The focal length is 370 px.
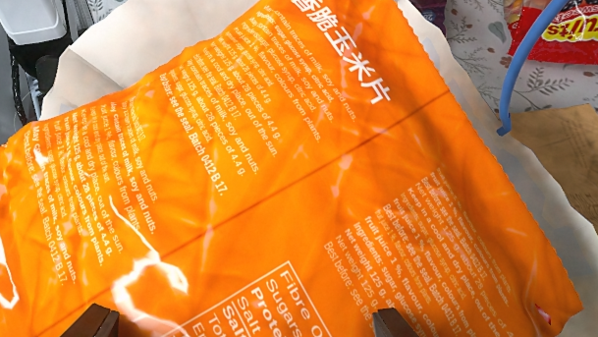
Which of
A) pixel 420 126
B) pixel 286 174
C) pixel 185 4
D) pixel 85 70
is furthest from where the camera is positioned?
pixel 185 4

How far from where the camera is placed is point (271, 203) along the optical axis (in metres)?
0.085

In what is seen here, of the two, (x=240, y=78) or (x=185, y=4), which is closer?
(x=240, y=78)

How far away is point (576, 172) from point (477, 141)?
39.0cm

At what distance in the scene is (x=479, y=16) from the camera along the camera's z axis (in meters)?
0.513

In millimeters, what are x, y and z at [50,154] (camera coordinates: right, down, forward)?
(-69, -4, 93)

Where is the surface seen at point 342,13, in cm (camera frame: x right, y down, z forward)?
(1.2, -4.7, 11.1)

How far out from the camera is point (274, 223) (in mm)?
84

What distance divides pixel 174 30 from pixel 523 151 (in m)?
0.193

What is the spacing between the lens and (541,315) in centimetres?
11.9

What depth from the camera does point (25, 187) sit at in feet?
0.305

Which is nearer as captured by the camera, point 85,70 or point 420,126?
point 420,126

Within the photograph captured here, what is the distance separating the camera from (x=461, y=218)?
106 millimetres

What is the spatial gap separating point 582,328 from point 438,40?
124 millimetres

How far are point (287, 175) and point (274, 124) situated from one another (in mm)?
13

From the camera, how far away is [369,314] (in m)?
0.088

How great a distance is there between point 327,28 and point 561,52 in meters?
0.474

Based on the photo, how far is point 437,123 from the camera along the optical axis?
11.6 centimetres

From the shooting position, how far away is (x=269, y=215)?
0.084 m

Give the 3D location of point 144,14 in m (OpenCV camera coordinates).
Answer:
(-0.092, -0.091, 0.199)

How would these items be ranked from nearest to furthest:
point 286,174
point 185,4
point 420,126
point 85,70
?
point 286,174 → point 420,126 → point 85,70 → point 185,4

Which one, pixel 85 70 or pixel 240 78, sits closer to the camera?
pixel 240 78
